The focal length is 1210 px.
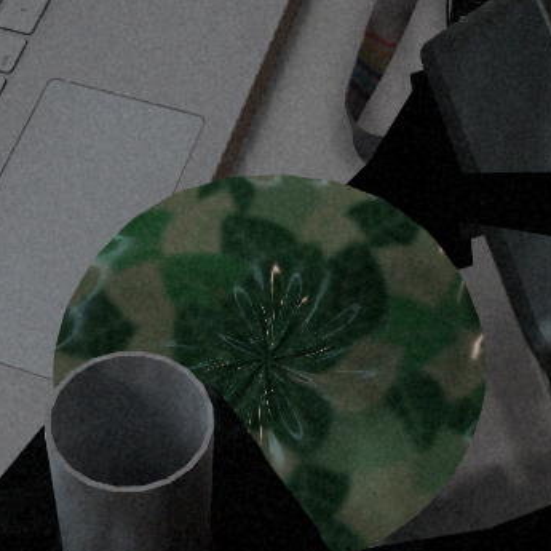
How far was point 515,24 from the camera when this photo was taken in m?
0.221

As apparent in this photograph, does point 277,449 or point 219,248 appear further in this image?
point 219,248

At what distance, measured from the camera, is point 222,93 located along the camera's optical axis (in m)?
0.433

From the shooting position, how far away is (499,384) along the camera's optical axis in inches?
15.13

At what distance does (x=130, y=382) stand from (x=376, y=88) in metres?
0.366

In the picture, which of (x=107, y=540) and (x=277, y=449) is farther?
(x=277, y=449)

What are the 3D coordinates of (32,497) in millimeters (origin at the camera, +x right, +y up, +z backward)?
(-19, -18, -96)

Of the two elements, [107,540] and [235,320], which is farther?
[235,320]

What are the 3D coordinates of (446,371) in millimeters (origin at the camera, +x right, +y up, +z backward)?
(36, -20, -255)

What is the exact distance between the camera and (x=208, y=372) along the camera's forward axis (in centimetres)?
25.9

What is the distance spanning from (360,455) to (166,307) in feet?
0.178

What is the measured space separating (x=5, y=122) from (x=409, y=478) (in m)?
0.243

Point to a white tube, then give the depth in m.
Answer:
(138, 438), 0.091 m

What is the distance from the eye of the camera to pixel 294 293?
26.7cm

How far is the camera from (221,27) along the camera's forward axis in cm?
44.7

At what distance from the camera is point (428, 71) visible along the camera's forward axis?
0.753 ft

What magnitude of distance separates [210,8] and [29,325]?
5.56 inches

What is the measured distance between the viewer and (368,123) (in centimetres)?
43.4
